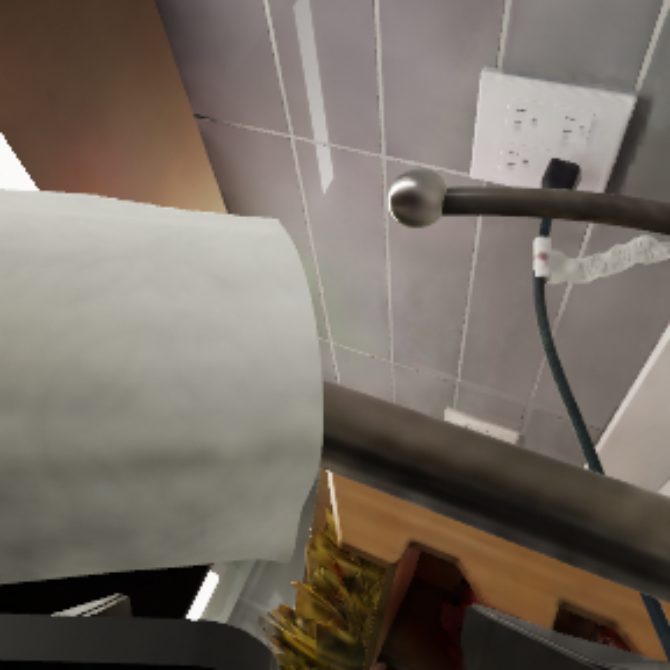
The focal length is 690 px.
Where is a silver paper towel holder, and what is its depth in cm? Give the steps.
Location: (433, 454)
Endpoints: (553, 558), (584, 467)
Size in pixels = √((584 - 553)² + (558 - 467)²) = 96 px
True size ≈ 2.4 cm
Distance from the camera = focal length × true size / size in pixels = 690 × 2.4 / 96 = 17.2 cm
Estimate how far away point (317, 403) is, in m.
0.16
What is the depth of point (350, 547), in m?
0.64
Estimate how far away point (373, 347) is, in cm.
103.9
